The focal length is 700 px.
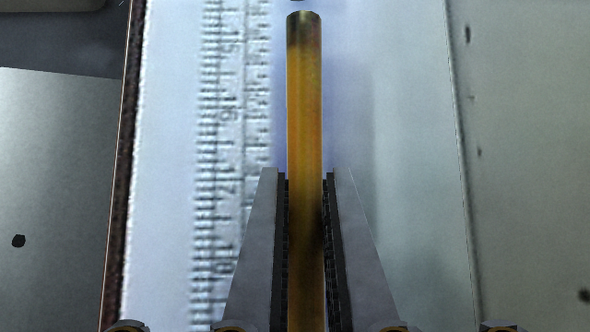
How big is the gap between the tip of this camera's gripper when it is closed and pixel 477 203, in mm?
57

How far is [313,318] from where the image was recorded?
0.185 m

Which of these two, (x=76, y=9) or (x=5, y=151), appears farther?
(x=76, y=9)

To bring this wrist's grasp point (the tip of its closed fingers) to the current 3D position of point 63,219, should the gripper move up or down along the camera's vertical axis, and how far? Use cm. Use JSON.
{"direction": "down", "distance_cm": 4.0}

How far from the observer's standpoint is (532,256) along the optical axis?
21.0 centimetres

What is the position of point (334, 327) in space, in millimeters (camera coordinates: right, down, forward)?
(8, 32, 139)

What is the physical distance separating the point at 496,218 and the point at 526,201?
0.037 ft

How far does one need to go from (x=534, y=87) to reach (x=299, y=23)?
3.21 inches

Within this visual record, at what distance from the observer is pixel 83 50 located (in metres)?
1.106

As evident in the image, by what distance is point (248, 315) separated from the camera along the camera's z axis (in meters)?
0.130

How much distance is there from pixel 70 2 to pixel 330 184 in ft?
3.331

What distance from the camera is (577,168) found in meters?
0.221

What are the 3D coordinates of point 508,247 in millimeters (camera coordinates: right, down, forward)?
(65, 25, 211)

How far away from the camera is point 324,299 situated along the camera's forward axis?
0.190m

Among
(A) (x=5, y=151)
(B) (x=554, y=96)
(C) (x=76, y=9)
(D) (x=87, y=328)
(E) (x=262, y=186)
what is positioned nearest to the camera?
(E) (x=262, y=186)

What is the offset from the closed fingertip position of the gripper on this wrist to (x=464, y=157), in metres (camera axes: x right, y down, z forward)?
(0.051, -0.014, 0.025)

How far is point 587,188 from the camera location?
0.218m

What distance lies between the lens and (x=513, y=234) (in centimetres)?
21.3

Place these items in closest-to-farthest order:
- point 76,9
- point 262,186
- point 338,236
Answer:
point 338,236
point 262,186
point 76,9

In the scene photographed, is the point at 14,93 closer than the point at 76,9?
Yes

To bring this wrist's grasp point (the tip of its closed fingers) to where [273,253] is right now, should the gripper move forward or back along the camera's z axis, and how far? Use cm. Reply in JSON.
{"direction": "back", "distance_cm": 4.5}

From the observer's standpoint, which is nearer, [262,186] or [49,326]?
[262,186]

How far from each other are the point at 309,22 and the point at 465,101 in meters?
0.058

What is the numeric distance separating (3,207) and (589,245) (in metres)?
0.591

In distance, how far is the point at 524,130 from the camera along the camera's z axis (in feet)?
0.741

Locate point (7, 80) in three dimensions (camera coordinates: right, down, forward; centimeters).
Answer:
(-29.9, -8.9, 72.3)

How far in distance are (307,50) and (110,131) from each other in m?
0.522
